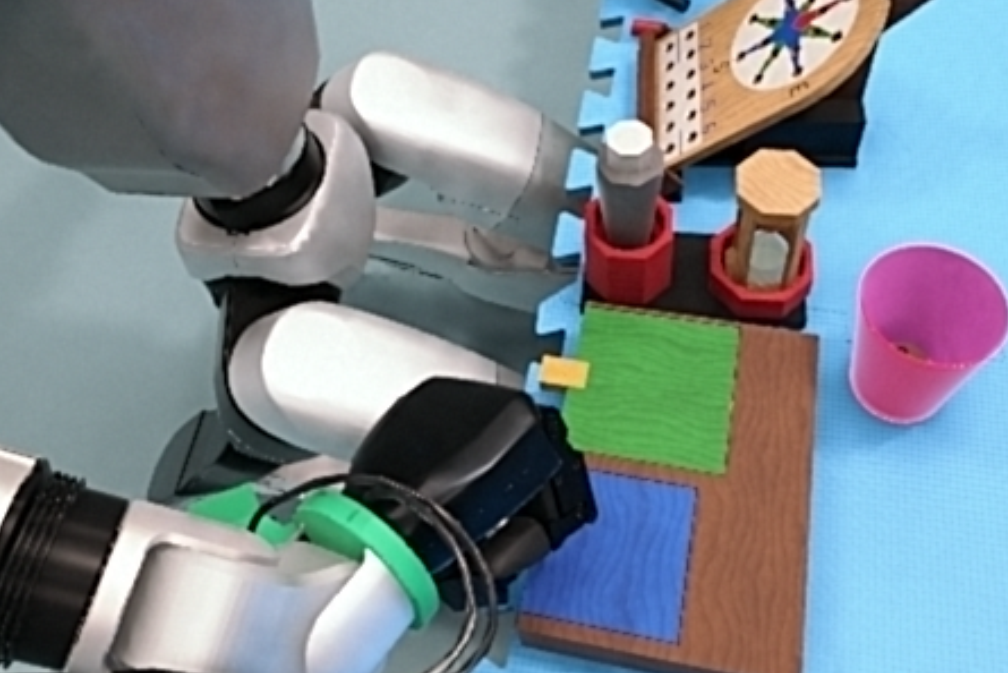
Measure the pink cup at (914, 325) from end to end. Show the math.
Real span: about 9.7 cm
Endpoints: (853, 387), (977, 262)
Apparent span = sqrt((977 - 853)^2 + (387 - 262)^2) = 176 px
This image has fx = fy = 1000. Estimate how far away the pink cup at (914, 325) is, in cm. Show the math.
Distance from the camera = focal length * real span / apparent span = 1000 * 9.7 / 176 = 55.1 cm
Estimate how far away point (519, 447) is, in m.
0.41
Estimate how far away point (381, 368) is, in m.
0.65
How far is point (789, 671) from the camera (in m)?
0.46
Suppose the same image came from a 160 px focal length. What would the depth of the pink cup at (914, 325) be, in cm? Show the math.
Distance from the camera = focal length * real span / apparent span = 160 * 9.7 / 176 = 8.8 cm
